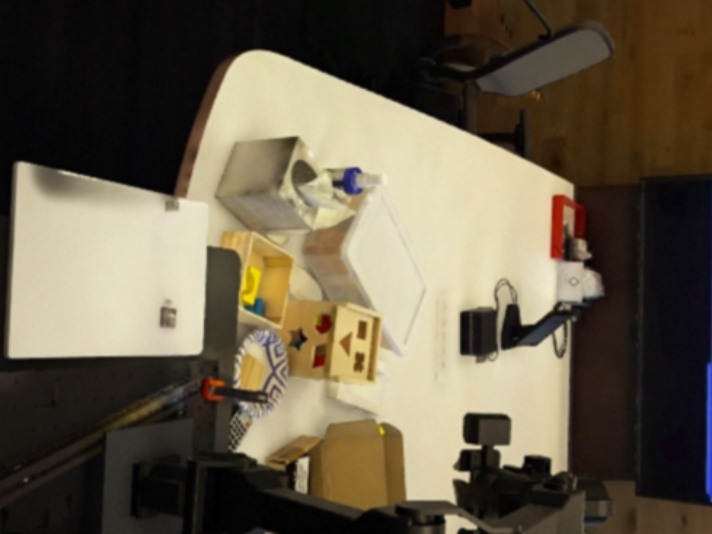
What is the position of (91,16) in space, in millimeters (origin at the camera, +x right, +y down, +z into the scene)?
(-674, -637, 2042)

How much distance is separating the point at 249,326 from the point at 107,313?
0.494 meters

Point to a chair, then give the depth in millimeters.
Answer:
[548, 54], 2608 millimeters

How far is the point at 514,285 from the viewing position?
2.635 metres

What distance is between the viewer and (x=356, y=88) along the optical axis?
171.4 centimetres

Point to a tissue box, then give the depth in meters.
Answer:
(265, 195), 1.265 meters

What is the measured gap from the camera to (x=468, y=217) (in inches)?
89.55

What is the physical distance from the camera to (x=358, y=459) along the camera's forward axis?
154.2 centimetres

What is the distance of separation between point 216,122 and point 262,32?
1458 millimetres

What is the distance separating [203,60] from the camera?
241.1 cm

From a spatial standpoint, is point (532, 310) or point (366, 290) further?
point (532, 310)

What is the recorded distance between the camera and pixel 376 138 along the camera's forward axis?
5.891 feet

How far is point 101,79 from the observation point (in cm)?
207.3

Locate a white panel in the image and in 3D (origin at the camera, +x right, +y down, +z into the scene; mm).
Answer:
[101,264], at (-289, -3, 911)

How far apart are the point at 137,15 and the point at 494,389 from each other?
1.508 m

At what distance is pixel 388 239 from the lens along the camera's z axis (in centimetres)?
159.8

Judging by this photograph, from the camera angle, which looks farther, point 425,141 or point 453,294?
point 453,294

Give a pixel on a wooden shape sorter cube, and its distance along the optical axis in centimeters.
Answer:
[345,360], 143.3 centimeters

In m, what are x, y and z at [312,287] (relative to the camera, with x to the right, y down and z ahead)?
(-0.086, 0.040, 1.571)

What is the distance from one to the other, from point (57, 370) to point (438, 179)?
4.566ft

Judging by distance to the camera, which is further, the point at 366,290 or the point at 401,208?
the point at 401,208
